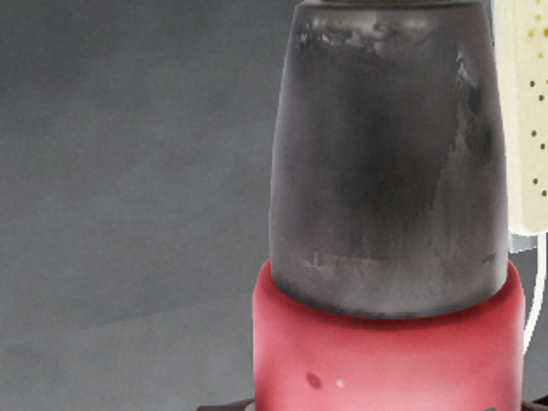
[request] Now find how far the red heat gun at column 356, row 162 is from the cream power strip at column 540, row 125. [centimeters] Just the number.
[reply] 51.0
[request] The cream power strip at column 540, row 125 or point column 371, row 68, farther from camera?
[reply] cream power strip at column 540, row 125
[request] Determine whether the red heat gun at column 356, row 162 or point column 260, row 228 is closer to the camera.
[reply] red heat gun at column 356, row 162
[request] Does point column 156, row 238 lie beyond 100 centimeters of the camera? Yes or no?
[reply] no
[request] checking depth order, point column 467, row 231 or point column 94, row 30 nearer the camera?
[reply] point column 467, row 231
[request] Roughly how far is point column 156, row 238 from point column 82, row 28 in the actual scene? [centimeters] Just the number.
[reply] 16.0
